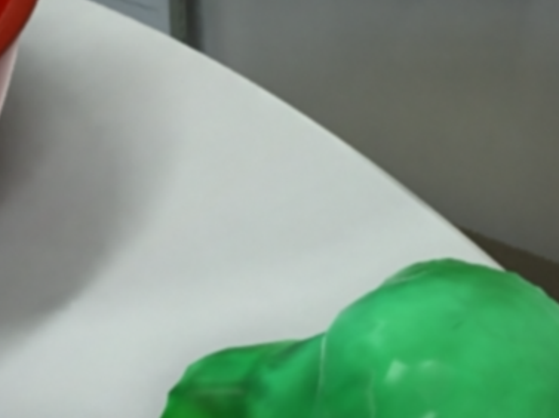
### Which one is less deep in the scene, the spot at pixel (129, 157) or the spot at pixel (25, 386)?
the spot at pixel (25, 386)

### Depth of the spot at pixel (149, 295) from the viewer? A rough figure will do.
8 inches

### I want to know how far the spot at pixel (412, 22) is from the camera. A rough figure will do.
42 inches

### i need the depth for the spot at pixel (119, 291)
A rough figure will do.
8 inches

